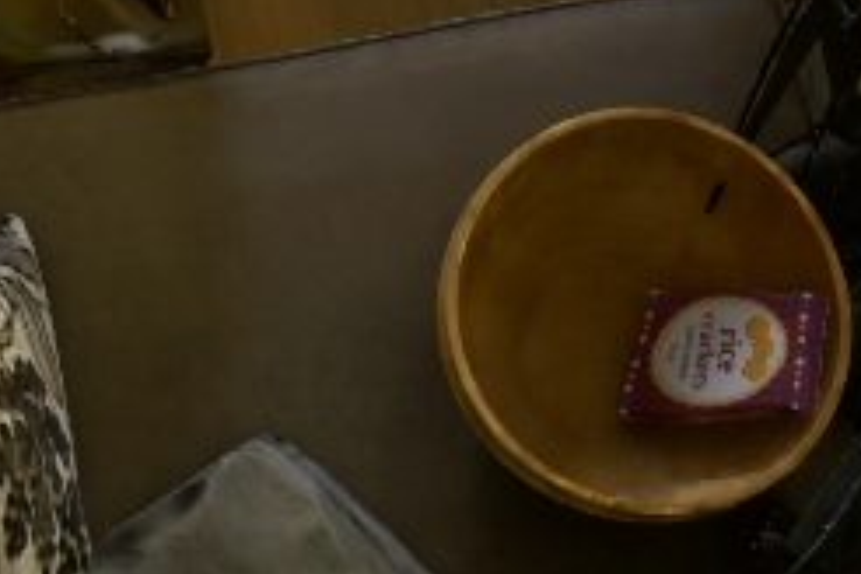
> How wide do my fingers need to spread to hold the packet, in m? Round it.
0.1 m
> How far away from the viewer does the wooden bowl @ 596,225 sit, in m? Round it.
2.3 m
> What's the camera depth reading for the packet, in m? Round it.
2.2 m
